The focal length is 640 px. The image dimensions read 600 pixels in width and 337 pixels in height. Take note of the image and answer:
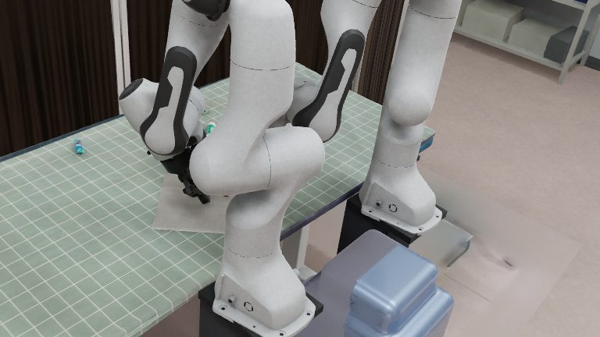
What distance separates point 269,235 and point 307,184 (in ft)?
1.698

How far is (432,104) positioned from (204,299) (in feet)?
2.137

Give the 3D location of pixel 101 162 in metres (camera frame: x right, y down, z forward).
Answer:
(-0.530, -0.016, 1.704)

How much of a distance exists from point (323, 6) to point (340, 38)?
8.8cm

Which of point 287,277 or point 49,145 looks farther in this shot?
point 49,145

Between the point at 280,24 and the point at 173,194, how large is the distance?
73.2 cm

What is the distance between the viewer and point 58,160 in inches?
66.61

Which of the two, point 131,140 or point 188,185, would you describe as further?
point 131,140

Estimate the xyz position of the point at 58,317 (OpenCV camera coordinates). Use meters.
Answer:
(-0.474, 0.294, 1.258)

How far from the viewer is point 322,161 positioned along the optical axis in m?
1.183

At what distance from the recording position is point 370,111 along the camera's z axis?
6.918ft

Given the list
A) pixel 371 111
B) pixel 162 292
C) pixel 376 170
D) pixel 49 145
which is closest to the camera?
pixel 162 292

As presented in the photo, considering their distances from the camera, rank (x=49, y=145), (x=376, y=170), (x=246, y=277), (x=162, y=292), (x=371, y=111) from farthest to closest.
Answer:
(x=371, y=111)
(x=49, y=145)
(x=376, y=170)
(x=162, y=292)
(x=246, y=277)

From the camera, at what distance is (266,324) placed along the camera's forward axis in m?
1.265

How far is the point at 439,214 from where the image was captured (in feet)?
5.400

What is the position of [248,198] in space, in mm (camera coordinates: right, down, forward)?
(-99, 58, 1222)

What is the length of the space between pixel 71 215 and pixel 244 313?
517 mm

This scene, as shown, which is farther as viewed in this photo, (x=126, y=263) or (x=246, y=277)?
(x=126, y=263)

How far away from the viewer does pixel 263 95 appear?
105.7 centimetres

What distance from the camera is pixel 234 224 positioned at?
3.968 feet

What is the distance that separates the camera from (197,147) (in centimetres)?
112.0

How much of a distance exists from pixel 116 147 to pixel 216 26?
28.14 inches

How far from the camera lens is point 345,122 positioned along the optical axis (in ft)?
6.657
